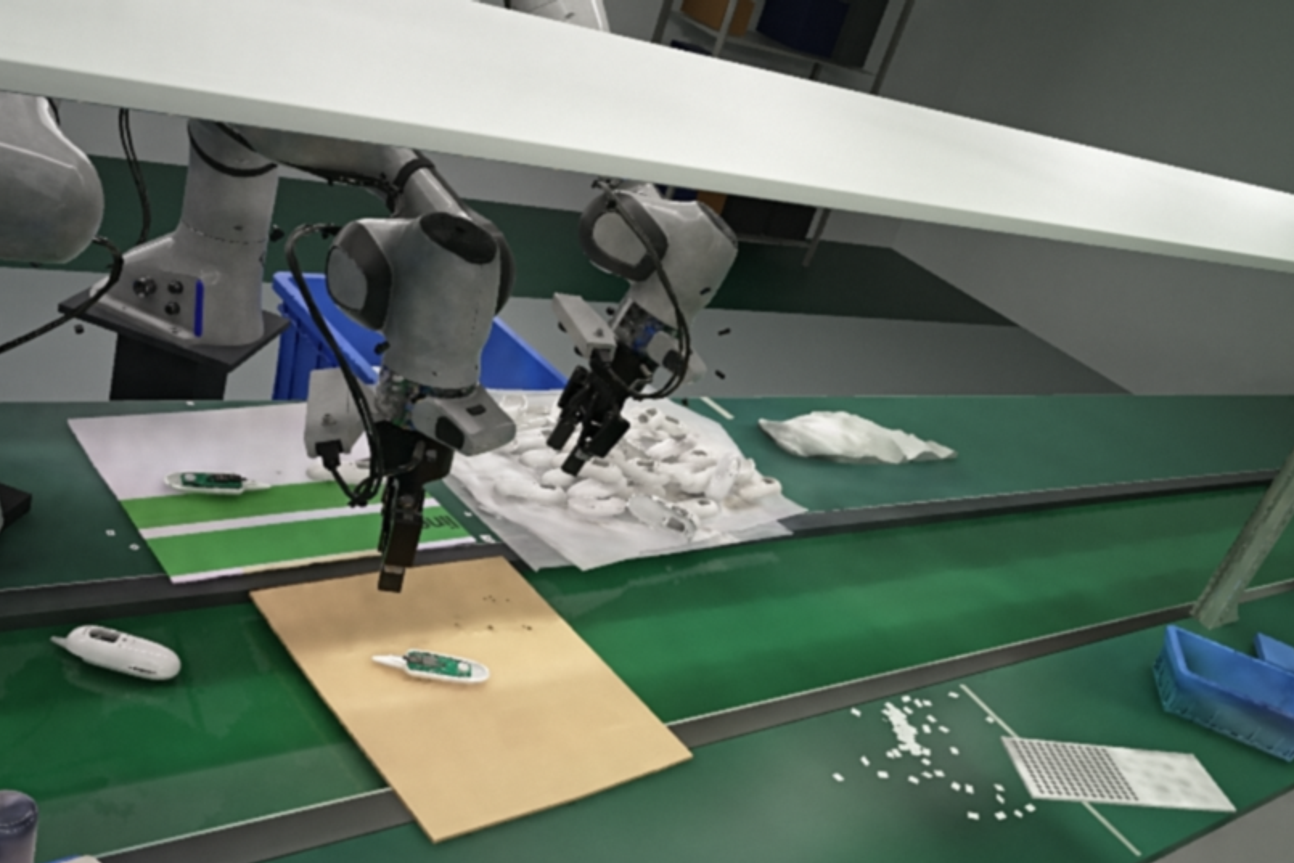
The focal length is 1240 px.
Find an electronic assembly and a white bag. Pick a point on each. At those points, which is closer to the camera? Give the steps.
Electronic assembly: pixel (436, 666), depth ≈ 119.0 cm
White bag: pixel (852, 442), depth ≈ 203.5 cm
Comparison: 119.0 < 203.5
Closer: electronic assembly
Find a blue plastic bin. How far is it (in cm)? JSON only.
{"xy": [1267, 714], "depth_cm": 158.4}
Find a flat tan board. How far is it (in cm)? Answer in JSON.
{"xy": [565, 706], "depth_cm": 122.6}
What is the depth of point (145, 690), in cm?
109.1
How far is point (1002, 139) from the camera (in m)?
1.47
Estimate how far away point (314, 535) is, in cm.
134.1
